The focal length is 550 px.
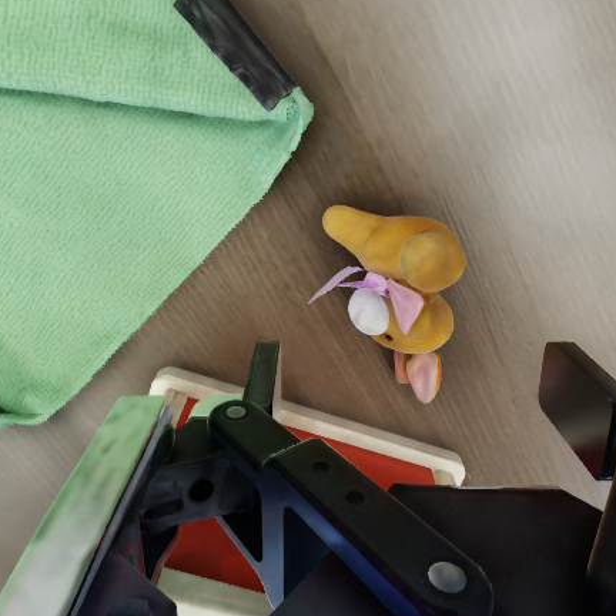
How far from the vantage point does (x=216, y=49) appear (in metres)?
0.181

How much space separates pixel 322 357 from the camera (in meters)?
0.241

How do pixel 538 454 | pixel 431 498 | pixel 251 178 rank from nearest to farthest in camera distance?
pixel 431 498 < pixel 251 178 < pixel 538 454

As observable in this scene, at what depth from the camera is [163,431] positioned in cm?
11.0

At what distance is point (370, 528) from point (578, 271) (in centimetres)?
18.2

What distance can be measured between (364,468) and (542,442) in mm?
88

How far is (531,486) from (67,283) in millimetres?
195

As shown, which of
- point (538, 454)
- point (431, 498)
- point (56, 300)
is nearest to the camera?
point (431, 498)

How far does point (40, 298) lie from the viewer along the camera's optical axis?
23.1 cm

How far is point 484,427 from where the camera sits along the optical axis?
0.254 m

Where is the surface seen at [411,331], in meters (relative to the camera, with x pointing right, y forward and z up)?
(0.035, 0.186, -0.008)

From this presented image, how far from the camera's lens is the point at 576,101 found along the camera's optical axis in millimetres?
198

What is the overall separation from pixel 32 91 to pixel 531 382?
0.235m

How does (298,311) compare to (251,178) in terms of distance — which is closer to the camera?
(251,178)

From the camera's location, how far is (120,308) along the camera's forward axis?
0.762ft

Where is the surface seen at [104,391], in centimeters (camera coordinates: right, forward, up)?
(-9.3, 25.0, -3.8)

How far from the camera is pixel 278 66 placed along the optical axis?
0.595 feet

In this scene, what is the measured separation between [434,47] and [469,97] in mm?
22

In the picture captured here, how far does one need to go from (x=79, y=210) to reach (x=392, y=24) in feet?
0.454

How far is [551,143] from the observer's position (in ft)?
0.668

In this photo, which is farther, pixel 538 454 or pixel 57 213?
pixel 538 454

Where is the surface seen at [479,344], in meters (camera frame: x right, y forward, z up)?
(0.074, 0.237, -0.016)

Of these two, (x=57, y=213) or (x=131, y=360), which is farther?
(x=131, y=360)
